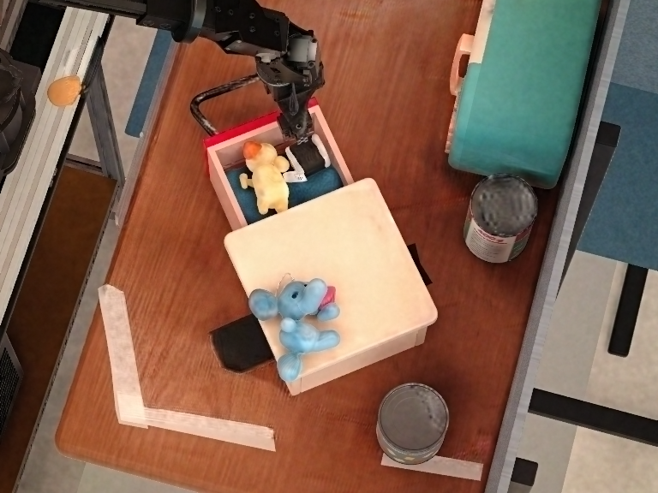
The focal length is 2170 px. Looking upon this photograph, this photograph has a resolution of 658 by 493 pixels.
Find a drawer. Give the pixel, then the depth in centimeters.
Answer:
(261, 128), 199.7 centimeters

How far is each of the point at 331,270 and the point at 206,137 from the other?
0.747ft

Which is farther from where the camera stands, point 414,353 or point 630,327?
point 630,327

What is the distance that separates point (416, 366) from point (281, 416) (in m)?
0.134

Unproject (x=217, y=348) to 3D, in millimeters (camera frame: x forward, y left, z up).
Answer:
(2016, 104, -95)

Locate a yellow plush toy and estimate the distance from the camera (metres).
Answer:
(278, 191), 1.982 metres

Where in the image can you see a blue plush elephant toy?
(308, 299)

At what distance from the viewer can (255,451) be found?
6.515 feet

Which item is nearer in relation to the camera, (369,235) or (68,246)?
(369,235)

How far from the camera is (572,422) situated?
2.662 m

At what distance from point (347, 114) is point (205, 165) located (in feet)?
0.481

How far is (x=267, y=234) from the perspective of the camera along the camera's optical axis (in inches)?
76.64

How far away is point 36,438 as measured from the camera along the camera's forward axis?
2655 millimetres

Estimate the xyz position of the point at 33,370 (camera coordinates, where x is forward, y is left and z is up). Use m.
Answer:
(2.514, 0.342, -0.144)

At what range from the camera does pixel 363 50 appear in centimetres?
211.5

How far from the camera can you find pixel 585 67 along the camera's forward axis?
195.4 centimetres

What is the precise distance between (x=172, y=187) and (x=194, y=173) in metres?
0.026

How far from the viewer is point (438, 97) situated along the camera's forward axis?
2.100m

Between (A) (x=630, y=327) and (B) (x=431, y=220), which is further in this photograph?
(A) (x=630, y=327)

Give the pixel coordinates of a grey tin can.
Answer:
(425, 410)

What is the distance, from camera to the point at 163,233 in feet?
6.729
